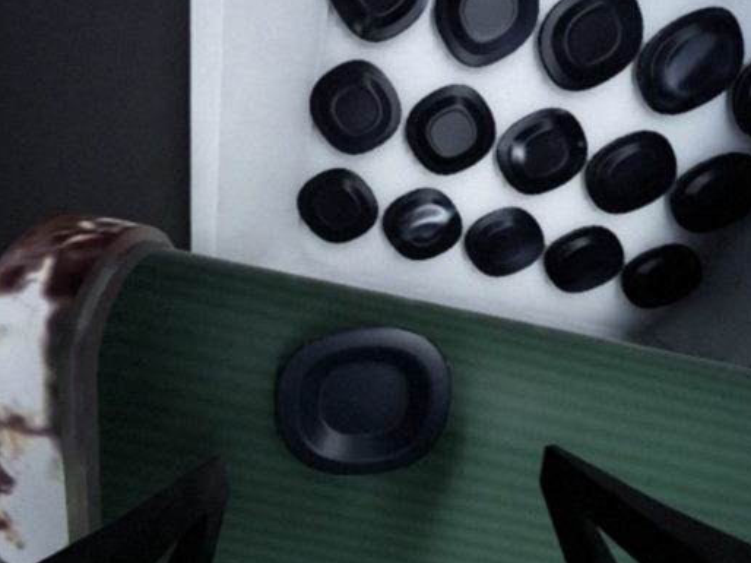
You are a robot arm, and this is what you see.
How wide does the rounded disc seen at (392, 375) measure?
Options: 6.1 centimetres | 10.0 centimetres | 3.7 centimetres | 16.3 centimetres
6.1 centimetres
I want to know how far the rounded disc seen at (392, 375) is from the camera.
Options: 13.8 centimetres | 6.8 centimetres
13.8 centimetres
